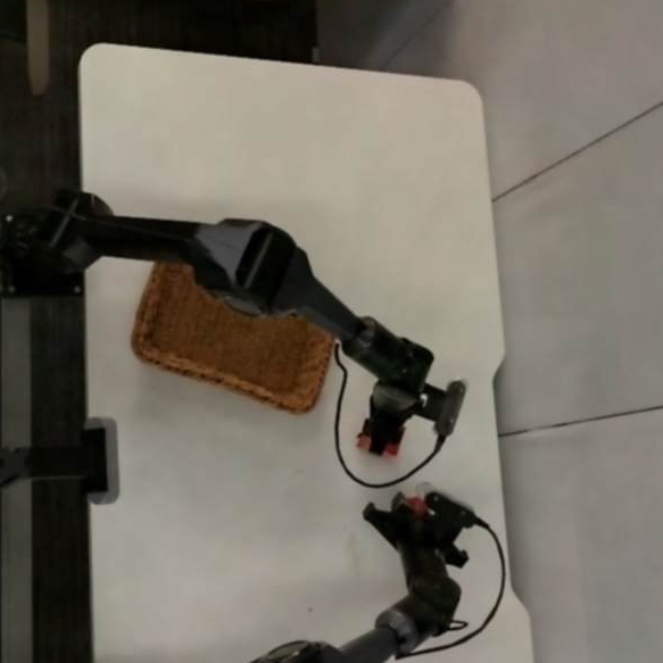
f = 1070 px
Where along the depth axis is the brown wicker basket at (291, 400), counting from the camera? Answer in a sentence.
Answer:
The estimated depth of the brown wicker basket at (291, 400) from the camera is 1.60 m.
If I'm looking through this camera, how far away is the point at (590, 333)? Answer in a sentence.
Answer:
The camera depth at the point at (590, 333) is 1.59 m.
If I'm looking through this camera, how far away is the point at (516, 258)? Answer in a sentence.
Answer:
The estimated depth of the point at (516, 258) from the camera is 1.77 m.
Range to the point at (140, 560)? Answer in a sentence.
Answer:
The depth of the point at (140, 560) is 1.52 m.
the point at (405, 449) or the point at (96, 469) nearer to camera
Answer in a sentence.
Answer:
For the point at (405, 449) versus the point at (96, 469), closer to the camera is the point at (96, 469).
